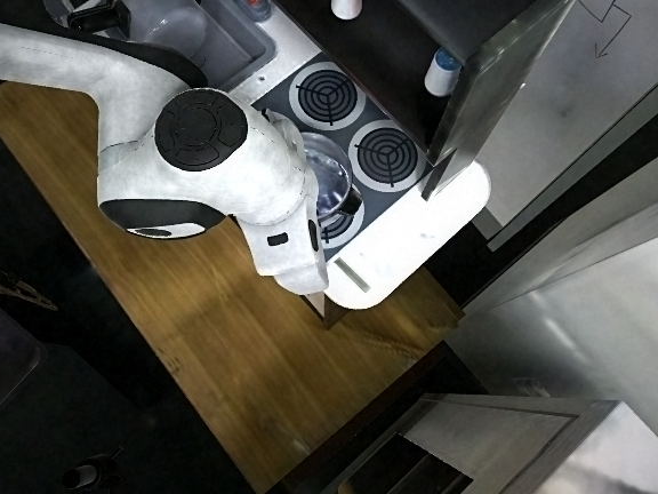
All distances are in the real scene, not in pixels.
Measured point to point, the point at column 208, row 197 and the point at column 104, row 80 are six inches apart.
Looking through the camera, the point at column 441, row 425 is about forty inches away.
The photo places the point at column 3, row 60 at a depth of seventeen inches.
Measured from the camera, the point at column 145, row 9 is thirty-two inches away.
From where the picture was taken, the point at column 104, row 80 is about nineteen inches away.
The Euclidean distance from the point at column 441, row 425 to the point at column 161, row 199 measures thirty inches.
